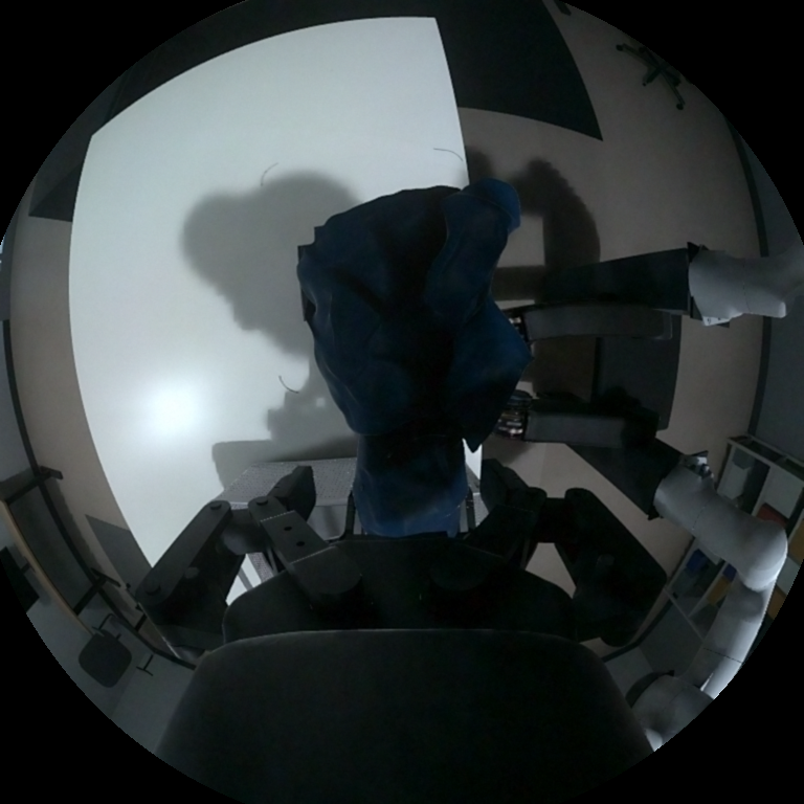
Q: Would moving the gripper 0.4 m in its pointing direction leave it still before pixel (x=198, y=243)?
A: no
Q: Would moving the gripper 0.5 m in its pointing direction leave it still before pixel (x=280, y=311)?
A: no
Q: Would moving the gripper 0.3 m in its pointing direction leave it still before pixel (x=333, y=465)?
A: no
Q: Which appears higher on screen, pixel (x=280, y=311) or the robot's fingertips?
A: pixel (x=280, y=311)
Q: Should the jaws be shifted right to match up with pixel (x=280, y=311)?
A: no
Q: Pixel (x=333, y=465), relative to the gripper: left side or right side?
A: left
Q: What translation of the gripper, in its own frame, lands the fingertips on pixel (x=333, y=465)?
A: 0.086 m to the left, then 0.089 m down, then 0.229 m forward
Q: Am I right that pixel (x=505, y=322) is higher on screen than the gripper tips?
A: yes
